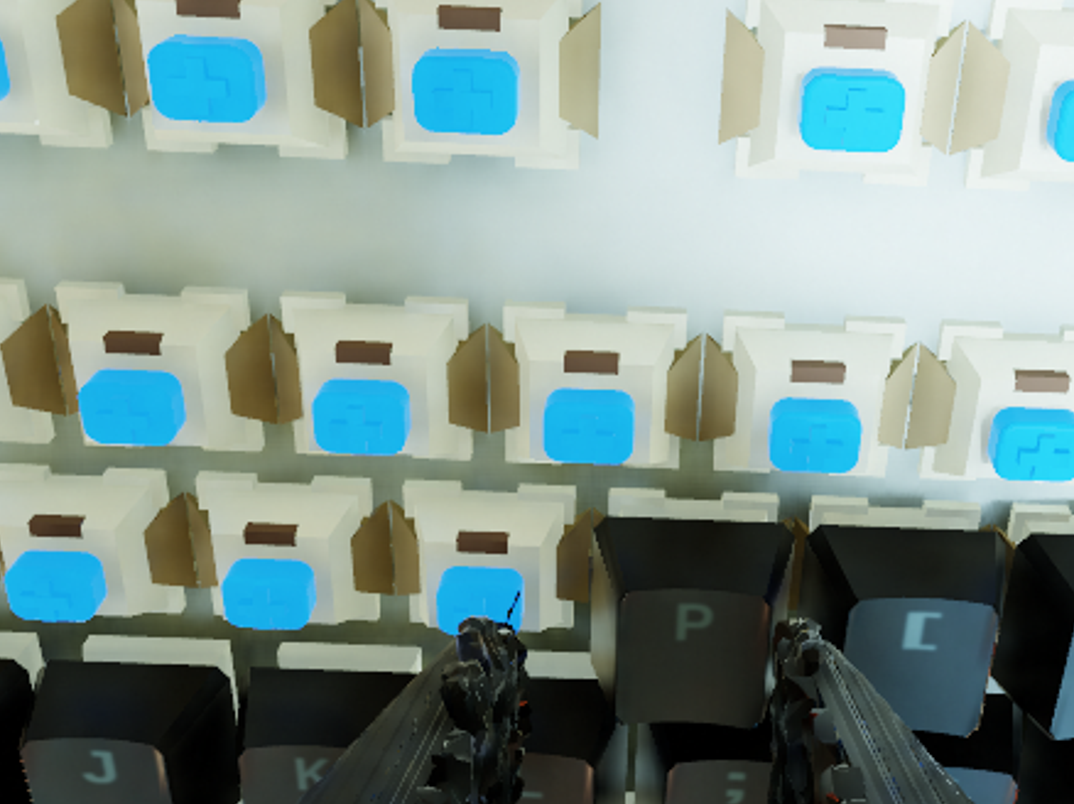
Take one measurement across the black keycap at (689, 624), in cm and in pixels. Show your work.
Actual span ≈ 1.7 cm
Opposite edges: (686, 720), (694, 519)
Span in pixels = √((694 - 686)² + (720 - 519)²) = 201 px
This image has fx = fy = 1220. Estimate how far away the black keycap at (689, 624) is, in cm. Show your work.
Distance = focal length · actual span / span in pixels = 1220 · 1.7 / 201 = 10.3 cm
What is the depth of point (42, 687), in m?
0.112
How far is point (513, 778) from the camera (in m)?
0.097
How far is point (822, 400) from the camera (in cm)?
10.2
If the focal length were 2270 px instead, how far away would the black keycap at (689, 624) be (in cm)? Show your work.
Distance = focal length · actual span / span in pixels = 2270 · 1.7 / 201 = 19.2 cm
